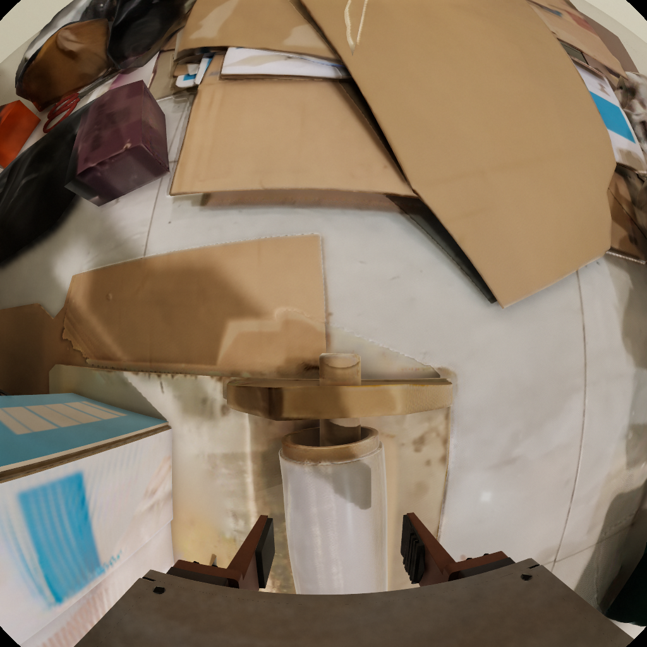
Tell me how far into the scene point [607, 154] sits, measured from the camera.
a) 24.6 centimeters
b) 11.8 centimeters
c) 5.6 centimeters
d) 2.7 centimeters
-> a
What's the range from the camera to the large cardboard sheet at [515, 133]?
a) 12.5 centimeters
b) 50.3 centimeters
c) 101.0 centimeters
d) 25.1 centimeters
-> d
So is the dark purple box at [128, 113] further from the camera than 10 centimeters, would you say?
a) Yes
b) No
-> a
